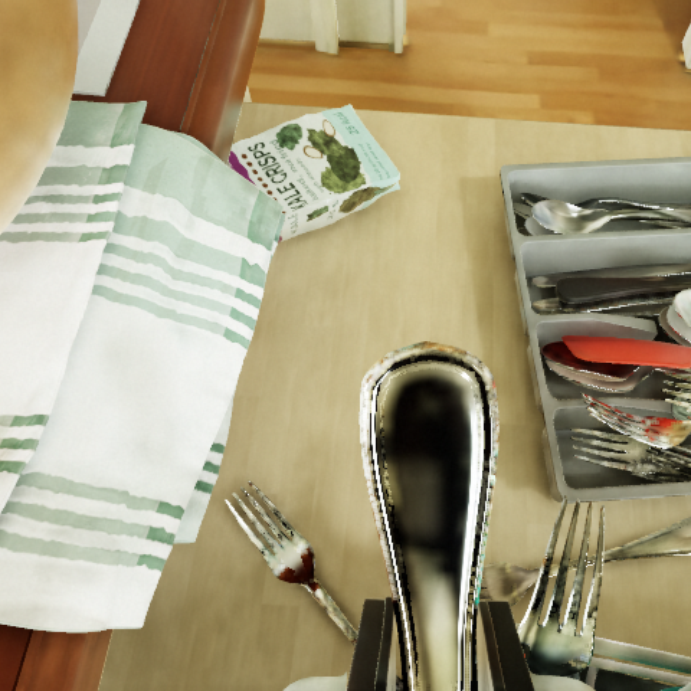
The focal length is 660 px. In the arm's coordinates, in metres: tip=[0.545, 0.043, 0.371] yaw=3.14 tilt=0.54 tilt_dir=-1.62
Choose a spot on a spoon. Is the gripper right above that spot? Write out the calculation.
Spoon: pixel (563, 219)
Spot straight below the gripper: (411, 661)
Offset right in the image: about 0.116 m
Offset up in the image: about 0.303 m
Image right, in the arm's axes = (cos(yaw), sin(yaw)) = (cos(3.14), sin(3.14)) = (-1.000, 0.002)
Image up, in the arm's axes = (-sin(yaw), cos(yaw)) = (-0.002, -1.000)
Move = offset right * image right + offset up * image up = 0.116 * (-1.000, 0.002) + 0.303 * (-0.002, -1.000) = (-0.117, -0.303) m
Goal = tip + move = (0.545, 0.043) + (-0.117, -0.303) = (0.428, -0.260) m
Length of the move = sqrt((-0.117)^2 + (-0.303)^2) = 0.325 m
Lined up (within 0.02 m)? 0.325 >= 0.02, so no
